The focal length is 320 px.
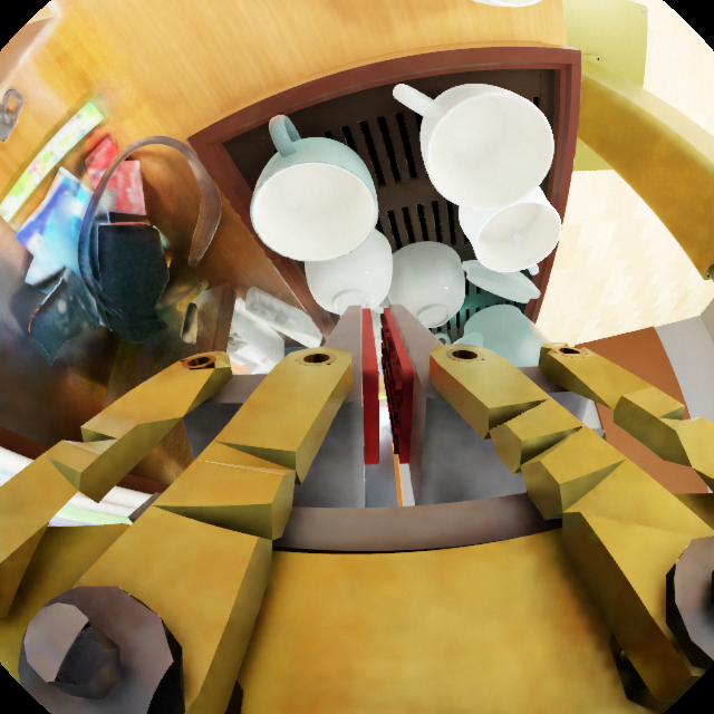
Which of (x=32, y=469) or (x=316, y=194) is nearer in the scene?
(x=32, y=469)

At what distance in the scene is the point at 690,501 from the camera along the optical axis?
18 millimetres

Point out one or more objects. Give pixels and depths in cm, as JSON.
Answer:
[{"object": "white teacup", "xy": [478, 161], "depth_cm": 15.4}, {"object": "dark curved band", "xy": [204, 230], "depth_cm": 21.0}, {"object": "black case", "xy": [144, 264], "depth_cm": 21.7}, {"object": "whitish elongated slab", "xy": [299, 322], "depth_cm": 34.5}]

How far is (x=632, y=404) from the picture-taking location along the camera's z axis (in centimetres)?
3.0

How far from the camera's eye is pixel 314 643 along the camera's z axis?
0.047 feet

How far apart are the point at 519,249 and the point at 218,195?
21.2cm

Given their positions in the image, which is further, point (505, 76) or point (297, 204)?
point (297, 204)

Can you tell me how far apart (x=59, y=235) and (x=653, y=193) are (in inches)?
28.52

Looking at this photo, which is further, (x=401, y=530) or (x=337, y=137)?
(x=337, y=137)

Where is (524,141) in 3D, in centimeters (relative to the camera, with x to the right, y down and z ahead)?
(8.8, -11.3, 12.8)

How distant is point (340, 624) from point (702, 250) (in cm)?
51.3

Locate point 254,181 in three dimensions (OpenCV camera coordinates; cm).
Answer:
(-6.2, -10.7, 17.1)

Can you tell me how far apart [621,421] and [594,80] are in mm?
655

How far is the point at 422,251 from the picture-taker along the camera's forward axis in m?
0.220

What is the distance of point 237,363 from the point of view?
355 millimetres

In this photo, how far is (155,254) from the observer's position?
0.218 m

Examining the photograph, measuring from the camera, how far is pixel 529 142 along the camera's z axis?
0.125 metres

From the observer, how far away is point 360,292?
0.202 meters
